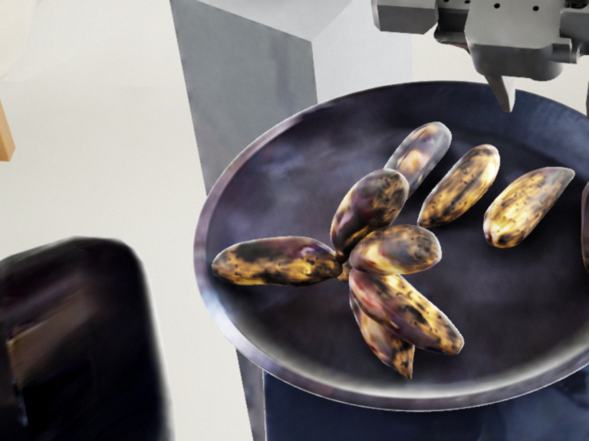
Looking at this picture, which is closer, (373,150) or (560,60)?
(560,60)

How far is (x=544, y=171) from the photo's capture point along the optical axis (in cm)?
90.2

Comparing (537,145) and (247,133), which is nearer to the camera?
(537,145)

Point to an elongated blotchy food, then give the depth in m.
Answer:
(435, 134), 0.946 m

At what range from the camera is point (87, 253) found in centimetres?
110.5

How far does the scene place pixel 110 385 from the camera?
1089 mm

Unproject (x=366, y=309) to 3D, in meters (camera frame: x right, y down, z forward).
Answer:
(0.042, 0.053, 0.826)

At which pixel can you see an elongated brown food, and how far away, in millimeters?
(477, 179), 909 millimeters

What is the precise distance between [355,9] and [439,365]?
14.81 inches

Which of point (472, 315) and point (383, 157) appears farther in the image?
point (383, 157)

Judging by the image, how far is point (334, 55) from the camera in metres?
1.10

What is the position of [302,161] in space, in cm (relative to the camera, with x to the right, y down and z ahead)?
(0.6, -4.1, 97.5)

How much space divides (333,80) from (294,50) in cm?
4.9

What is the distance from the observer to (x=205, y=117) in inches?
47.74

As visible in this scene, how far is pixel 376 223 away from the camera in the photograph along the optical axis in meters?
0.81

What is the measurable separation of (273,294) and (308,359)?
0.06 meters

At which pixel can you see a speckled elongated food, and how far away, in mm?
(543, 184), 894 mm

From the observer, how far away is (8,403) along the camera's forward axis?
1101 millimetres

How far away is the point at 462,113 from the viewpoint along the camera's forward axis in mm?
989

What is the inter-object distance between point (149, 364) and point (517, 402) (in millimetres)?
370
